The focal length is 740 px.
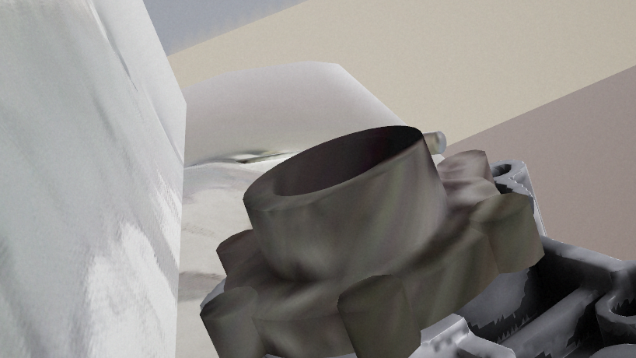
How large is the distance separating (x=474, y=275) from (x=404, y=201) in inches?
0.84

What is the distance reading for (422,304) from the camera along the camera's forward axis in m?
0.151

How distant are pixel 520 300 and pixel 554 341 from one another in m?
0.018

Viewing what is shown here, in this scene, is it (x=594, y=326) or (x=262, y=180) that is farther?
(x=262, y=180)

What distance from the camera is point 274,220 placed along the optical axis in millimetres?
163

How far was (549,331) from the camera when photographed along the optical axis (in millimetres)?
156

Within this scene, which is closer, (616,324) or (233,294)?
(616,324)

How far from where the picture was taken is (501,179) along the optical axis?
0.212 m

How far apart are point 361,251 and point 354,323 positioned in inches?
0.79

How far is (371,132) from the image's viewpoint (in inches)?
7.55

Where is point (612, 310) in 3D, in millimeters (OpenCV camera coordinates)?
(62, 27, 156)

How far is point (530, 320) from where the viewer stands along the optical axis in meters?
0.176

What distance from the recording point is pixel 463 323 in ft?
0.496

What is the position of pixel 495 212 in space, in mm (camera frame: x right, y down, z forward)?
(39, 7, 161)

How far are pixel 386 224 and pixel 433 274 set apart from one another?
1.5 centimetres

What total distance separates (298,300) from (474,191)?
53 millimetres

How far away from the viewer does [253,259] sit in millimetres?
191

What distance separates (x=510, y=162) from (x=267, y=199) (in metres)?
0.087

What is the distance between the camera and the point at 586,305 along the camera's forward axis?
6.32 inches

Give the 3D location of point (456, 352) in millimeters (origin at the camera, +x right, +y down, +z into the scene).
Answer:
(28, 35, 150)

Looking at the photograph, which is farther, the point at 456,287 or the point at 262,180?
the point at 262,180
